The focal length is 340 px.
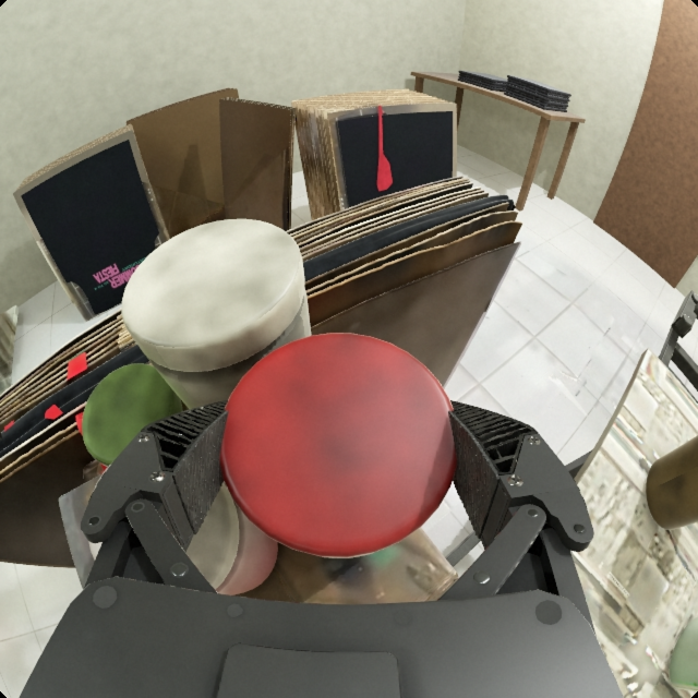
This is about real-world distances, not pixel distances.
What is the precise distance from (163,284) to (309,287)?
228 millimetres

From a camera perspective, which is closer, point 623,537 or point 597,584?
point 597,584

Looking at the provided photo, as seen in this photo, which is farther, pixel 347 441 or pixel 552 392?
pixel 552 392

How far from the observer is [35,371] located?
0.293 metres

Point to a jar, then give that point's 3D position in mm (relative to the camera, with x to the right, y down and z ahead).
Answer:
[382, 449], at (12, 37, 119)

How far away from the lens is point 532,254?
173.0cm

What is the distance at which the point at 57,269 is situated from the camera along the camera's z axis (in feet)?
3.828

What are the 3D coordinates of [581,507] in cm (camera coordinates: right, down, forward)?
(6.1, 4.2, 6.7)

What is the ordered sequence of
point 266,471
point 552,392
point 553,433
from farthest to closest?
1. point 552,392
2. point 553,433
3. point 266,471

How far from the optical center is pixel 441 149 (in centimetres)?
120.6

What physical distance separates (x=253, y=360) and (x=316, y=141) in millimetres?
1177

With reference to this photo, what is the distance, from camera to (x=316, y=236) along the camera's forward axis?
1.381 feet

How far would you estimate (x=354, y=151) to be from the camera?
1025 millimetres

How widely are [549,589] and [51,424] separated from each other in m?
0.413

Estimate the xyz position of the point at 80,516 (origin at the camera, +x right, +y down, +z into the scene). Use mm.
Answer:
(-267, 167, 230)

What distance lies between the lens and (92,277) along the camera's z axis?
4.308ft

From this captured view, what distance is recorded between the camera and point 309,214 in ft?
6.303

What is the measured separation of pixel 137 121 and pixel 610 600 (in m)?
2.122
